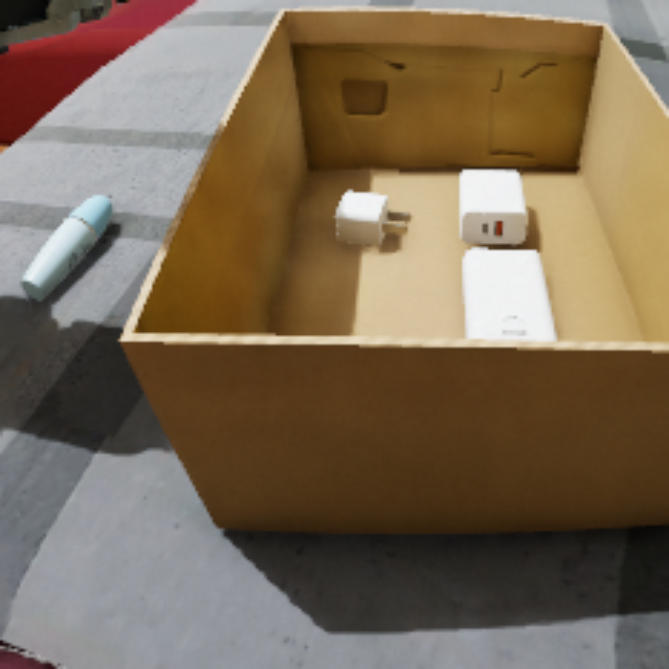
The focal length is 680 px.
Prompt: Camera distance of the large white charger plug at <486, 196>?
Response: Around 401 mm.

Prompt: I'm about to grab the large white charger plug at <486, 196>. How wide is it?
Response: About 40 mm.

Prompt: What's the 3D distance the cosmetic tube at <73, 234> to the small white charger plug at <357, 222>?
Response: The distance is about 188 mm.

